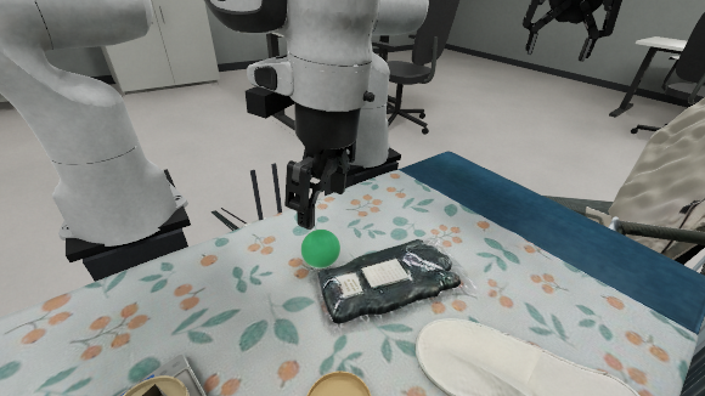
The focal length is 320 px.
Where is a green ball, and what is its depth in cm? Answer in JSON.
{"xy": [326, 255], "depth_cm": 48.4}
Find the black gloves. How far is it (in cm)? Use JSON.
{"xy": [336, 297], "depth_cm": 45.0}
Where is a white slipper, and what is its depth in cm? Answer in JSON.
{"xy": [443, 351], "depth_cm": 40.6}
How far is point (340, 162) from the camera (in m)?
0.434
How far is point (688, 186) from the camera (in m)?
0.859
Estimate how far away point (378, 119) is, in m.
0.736
